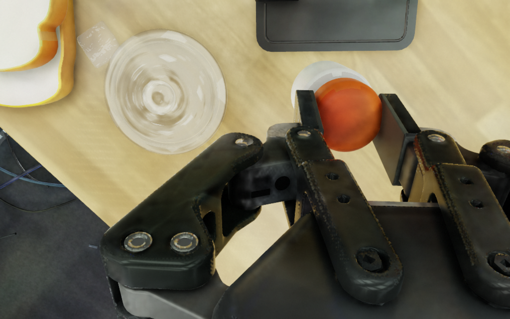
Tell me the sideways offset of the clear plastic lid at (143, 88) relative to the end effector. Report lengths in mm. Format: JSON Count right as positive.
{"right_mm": -128}
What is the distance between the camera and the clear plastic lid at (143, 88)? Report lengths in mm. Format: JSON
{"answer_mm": 310}
